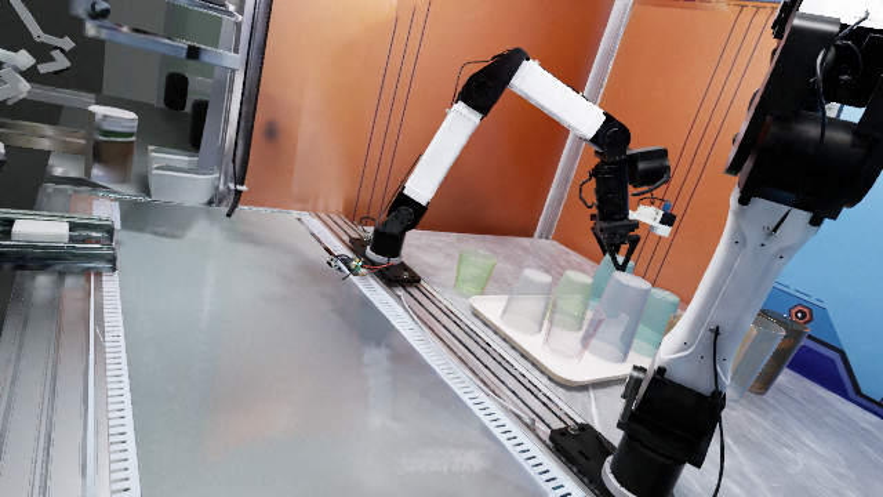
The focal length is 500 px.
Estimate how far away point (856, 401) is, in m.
1.00
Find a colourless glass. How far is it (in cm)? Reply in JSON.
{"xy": [569, 323], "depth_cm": 75.8}
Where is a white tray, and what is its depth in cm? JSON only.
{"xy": [598, 370], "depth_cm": 79.4}
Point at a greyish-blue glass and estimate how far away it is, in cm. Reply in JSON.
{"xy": [610, 347], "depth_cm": 82.9}
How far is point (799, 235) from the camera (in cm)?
38.8
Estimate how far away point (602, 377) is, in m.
0.74
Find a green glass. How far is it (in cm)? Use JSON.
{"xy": [479, 274], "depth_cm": 92.4}
